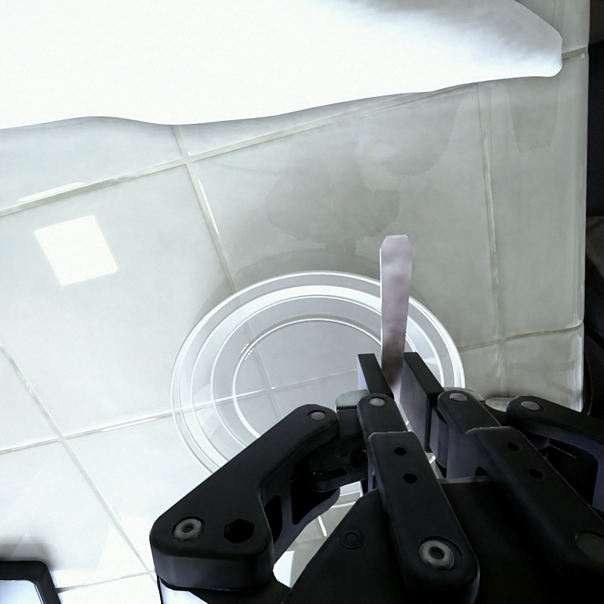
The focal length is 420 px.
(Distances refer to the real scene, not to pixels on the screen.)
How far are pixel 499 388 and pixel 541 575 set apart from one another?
0.23m

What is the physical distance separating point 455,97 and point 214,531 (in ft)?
0.71

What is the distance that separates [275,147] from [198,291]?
0.10m

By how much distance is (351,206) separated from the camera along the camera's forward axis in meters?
0.23

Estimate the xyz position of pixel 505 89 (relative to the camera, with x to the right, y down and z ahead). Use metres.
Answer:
(0.102, -0.106, 0.208)

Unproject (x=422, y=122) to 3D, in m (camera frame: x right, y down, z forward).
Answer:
(0.062, -0.092, 0.214)

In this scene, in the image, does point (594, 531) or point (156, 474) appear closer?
point (594, 531)

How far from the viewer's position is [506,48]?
16.6 centimetres

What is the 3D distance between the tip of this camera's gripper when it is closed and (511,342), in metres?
0.14

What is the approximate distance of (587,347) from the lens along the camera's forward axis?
0.87 meters

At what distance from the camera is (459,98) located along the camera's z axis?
0.687 feet

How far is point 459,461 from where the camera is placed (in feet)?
0.36

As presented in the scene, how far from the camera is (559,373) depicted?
274mm

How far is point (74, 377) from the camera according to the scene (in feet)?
0.90

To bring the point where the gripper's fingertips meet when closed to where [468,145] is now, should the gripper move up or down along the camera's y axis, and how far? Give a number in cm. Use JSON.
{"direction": "up", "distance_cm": 11.2}

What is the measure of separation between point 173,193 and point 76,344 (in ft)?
0.39

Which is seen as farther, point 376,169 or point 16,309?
point 16,309

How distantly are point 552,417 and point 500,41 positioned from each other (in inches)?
5.71

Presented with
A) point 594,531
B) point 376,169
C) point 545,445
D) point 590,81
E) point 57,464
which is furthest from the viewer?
point 590,81

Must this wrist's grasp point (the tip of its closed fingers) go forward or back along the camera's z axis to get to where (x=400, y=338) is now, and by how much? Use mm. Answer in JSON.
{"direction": "back", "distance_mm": 25}

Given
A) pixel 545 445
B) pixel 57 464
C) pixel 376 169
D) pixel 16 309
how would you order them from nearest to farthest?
pixel 545 445
pixel 376 169
pixel 16 309
pixel 57 464

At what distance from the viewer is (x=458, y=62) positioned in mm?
170

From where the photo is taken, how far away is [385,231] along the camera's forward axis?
0.24m

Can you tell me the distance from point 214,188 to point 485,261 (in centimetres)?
16.1

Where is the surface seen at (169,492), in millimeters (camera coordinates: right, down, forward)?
(-101, 146, 319)

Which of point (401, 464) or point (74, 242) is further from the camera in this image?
point (74, 242)

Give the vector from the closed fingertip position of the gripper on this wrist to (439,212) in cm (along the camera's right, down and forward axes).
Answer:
(4.2, -8.1, 6.3)
